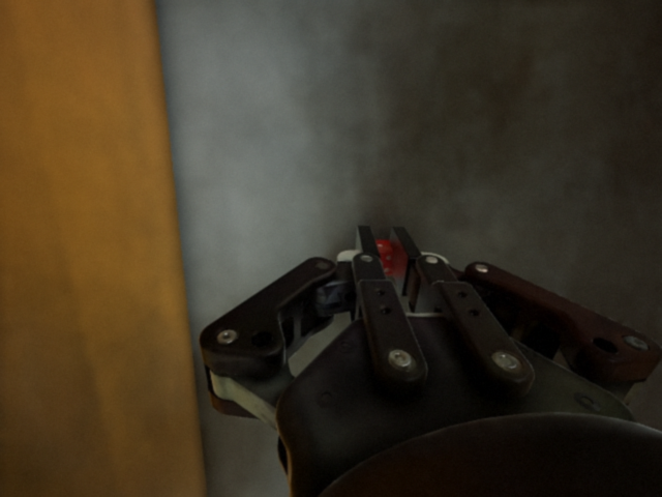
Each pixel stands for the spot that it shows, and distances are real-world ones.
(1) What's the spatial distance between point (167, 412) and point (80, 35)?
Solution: 18.7 centimeters.
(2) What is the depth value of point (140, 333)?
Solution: 14.9 centimeters.
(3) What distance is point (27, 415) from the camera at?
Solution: 9.2 centimeters.
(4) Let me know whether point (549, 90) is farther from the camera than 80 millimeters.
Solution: Yes.
